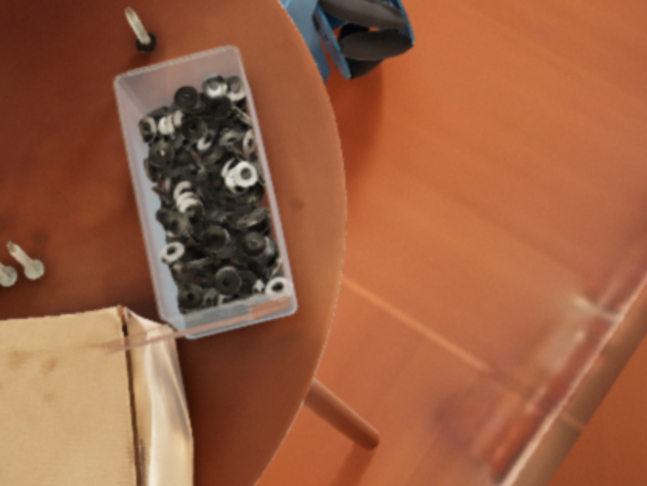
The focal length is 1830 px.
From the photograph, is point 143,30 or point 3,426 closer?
point 3,426

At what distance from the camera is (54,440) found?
101.0 cm

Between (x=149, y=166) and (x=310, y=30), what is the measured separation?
736 millimetres

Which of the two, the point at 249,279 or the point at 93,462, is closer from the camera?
the point at 93,462

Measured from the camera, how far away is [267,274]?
3.666 feet

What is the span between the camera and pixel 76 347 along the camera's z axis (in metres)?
1.025

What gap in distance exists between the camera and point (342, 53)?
187.5 centimetres

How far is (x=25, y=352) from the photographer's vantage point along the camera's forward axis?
1028 millimetres

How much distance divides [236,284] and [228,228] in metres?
0.048

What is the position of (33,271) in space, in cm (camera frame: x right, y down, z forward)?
(-18.1, 1.8, 114.3)

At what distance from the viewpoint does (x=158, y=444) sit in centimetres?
101.2

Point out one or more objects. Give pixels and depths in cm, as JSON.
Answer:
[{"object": "clear plastic washer box", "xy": [147, 95], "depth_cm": 115.2}]

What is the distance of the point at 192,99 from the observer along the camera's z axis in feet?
3.745

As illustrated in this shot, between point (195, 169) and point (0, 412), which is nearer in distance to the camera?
point (0, 412)

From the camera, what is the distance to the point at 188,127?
1136 mm

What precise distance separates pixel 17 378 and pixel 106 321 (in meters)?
0.059

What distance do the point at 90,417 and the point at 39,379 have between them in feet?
0.122

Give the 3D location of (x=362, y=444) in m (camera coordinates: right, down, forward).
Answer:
(0.040, 0.205, 1.865)
